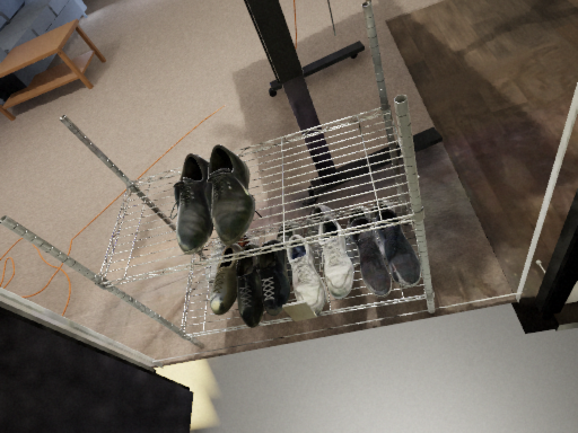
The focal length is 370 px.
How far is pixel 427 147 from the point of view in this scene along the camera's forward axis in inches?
65.22

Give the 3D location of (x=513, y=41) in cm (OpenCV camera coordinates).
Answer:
(115.8, -90.7, 192.8)

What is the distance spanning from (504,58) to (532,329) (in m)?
1.401

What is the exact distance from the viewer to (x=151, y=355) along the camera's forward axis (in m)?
1.561

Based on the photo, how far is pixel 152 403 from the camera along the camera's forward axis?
119.0cm

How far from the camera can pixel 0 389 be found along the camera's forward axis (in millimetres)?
776

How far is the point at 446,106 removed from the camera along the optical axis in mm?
1821

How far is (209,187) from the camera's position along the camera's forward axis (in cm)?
108.1

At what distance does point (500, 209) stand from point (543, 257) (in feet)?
0.770

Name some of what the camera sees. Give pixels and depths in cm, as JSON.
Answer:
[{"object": "wire shelf rack", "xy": [89, 274], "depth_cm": 103.5}, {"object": "white trainer", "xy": [334, 255], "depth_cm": 126.5}, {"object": "dark shoe", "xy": [403, 256], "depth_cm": 119.7}, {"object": "black shoe", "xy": [237, 208], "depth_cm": 96.1}]

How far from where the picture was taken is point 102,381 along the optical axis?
40.33 inches

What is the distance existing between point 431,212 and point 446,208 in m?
0.058

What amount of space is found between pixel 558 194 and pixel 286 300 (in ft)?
3.509

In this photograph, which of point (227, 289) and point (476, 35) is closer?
point (227, 289)

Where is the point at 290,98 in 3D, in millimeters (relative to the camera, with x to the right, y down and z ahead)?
(6, -421, 1332)

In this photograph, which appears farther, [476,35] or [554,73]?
[476,35]

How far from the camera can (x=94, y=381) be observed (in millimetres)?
1000

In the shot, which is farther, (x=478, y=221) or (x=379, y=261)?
(x=478, y=221)
